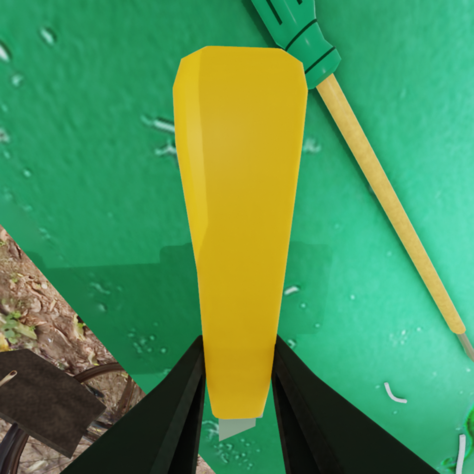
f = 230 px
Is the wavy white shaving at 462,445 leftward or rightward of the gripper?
Right.

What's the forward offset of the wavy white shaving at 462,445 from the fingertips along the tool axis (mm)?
40 mm.

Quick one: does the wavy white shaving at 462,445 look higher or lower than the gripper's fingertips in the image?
Lower.

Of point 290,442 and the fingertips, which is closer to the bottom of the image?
Point 290,442.

